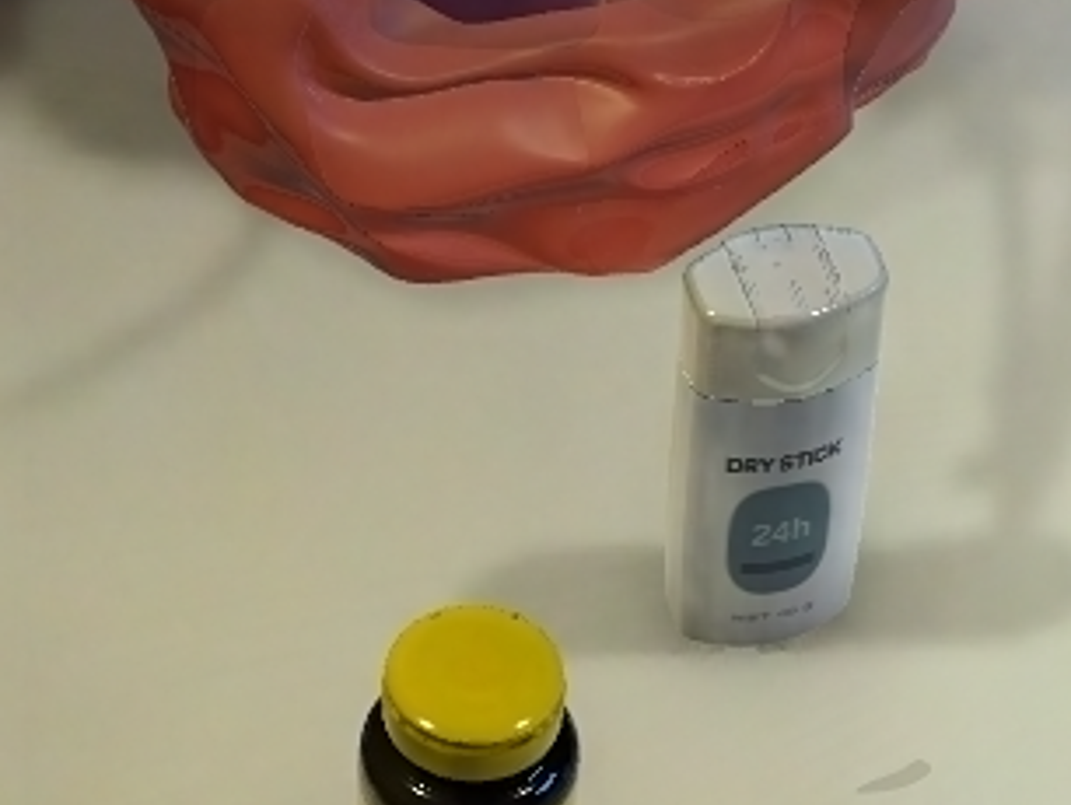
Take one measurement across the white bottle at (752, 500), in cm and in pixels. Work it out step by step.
Real span ~ 4.8 cm
Edge pixels: (665, 494), (863, 508)
Apparent span = sqrt((863 - 665)**2 + (508 - 494)**2) = 198 px
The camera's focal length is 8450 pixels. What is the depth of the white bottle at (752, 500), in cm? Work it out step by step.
Distance = focal length * real span / apparent span = 8450 * 4.8 / 198 = 204.8 cm
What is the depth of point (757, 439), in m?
1.970
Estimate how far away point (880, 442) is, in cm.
207.6
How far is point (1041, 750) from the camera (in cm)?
201.9
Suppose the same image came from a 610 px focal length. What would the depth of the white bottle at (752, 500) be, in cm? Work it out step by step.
Distance = focal length * real span / apparent span = 610 * 4.8 / 198 = 14.8 cm
